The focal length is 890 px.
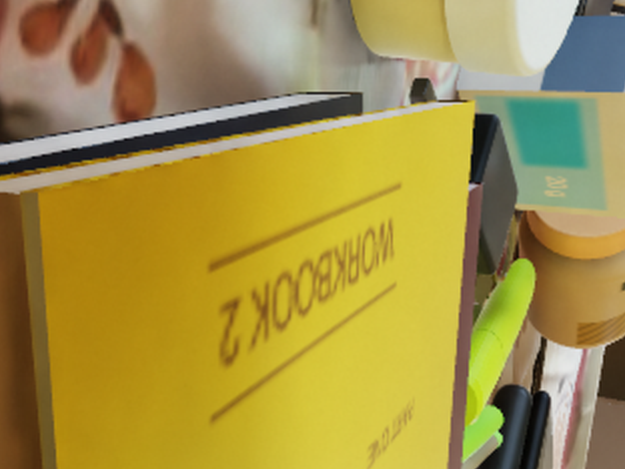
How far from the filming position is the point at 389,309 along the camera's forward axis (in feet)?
0.414

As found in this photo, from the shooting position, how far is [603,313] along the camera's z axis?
42.0 cm

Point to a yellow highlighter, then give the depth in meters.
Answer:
(501, 317), 0.336 meters

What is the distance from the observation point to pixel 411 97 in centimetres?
23.5

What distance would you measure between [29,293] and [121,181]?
0.43 inches

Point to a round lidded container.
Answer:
(385, 5)

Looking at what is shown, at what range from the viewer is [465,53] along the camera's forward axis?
20.4cm

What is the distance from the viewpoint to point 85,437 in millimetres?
58

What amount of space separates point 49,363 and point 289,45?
0.468 ft

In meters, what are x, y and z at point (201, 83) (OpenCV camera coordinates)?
(-0.021, -0.028, 0.171)

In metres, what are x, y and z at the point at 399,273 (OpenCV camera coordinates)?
(0.012, 0.006, 0.129)

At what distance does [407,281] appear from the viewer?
13.3cm

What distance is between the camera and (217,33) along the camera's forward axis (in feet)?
0.566

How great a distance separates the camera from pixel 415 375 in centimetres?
14.3

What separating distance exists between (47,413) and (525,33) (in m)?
0.164
